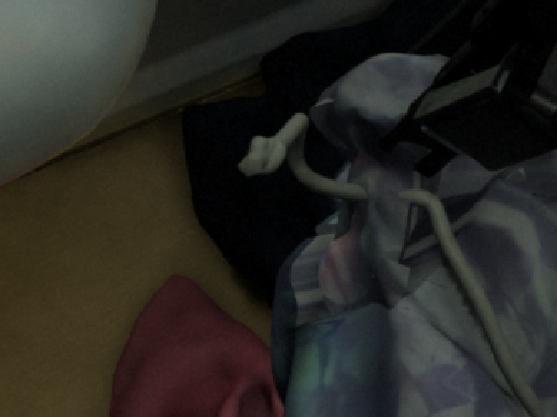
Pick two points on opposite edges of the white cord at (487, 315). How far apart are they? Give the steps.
Physical span ≈ 9.0 cm
Edge pixels: (413, 189), (545, 413)
Span in pixels = sqrt((545 - 413)^2 + (413 - 189)^2) = 260 px
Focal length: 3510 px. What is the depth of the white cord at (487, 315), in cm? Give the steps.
Distance from the camera = focal length * physical span / span in pixels = 3510 * 9.0 / 260 = 121.5 cm
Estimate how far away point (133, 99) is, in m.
1.641
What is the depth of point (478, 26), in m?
1.114
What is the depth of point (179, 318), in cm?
160.7
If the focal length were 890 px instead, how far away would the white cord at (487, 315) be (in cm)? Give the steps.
Distance from the camera = focal length * physical span / span in pixels = 890 * 9.0 / 260 = 30.8 cm
